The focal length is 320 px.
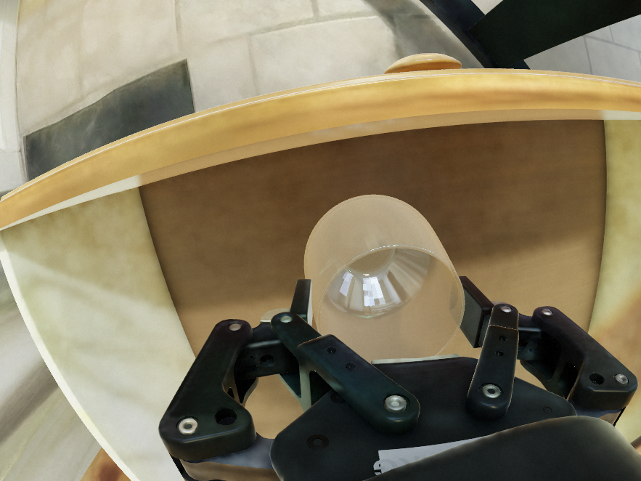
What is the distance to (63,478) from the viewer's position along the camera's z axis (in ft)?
1.52

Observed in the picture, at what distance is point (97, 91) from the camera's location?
23.30 inches

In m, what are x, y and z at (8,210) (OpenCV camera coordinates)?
(-0.132, -0.012, 0.087)

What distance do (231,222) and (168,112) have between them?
1.668ft

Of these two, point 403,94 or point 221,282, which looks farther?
point 221,282

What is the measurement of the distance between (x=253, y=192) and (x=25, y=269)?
7.02 inches

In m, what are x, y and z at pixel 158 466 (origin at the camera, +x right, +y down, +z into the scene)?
(-0.130, 0.181, 0.184)

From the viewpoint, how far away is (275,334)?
0.359 feet

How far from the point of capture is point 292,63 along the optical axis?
0.58 metres

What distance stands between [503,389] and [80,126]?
0.92 meters

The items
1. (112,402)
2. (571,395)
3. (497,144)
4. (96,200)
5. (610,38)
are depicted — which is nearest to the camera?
(571,395)

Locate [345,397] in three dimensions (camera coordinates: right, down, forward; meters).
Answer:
(0.006, 0.040, 0.074)

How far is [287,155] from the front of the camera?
241 millimetres

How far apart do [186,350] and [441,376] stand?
0.28 m

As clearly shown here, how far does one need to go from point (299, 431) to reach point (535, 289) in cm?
30.7

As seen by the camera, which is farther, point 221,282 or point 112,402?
point 221,282

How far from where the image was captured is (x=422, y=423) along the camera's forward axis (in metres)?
0.07

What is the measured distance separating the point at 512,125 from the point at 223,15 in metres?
0.63

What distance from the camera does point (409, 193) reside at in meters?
0.25

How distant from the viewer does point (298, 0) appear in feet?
1.77

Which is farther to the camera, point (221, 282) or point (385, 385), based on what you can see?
point (221, 282)

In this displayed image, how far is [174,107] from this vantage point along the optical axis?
0.60 metres

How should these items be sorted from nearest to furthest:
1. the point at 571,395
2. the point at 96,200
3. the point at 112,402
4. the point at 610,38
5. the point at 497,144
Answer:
the point at 571,395 → the point at 112,402 → the point at 96,200 → the point at 497,144 → the point at 610,38
